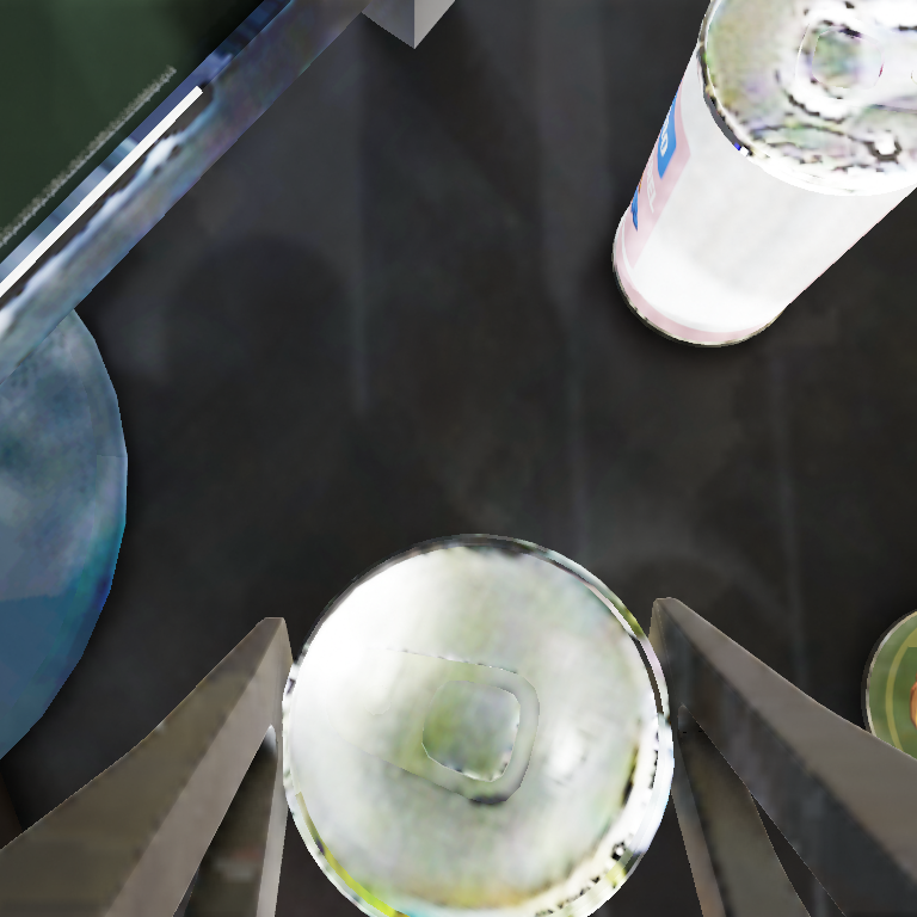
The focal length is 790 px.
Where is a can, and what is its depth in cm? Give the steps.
Pixel: (543, 771)
Opposite edges: (282, 725), (671, 725)
Apparent size = 671 - 282 = 389 px
Real size: about 5.3 cm
Depth = focal length * real size / apparent size = 790 * 5.3 / 389 = 10.8 cm
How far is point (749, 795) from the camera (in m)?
0.097
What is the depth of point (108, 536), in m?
0.214
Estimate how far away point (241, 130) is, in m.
0.178
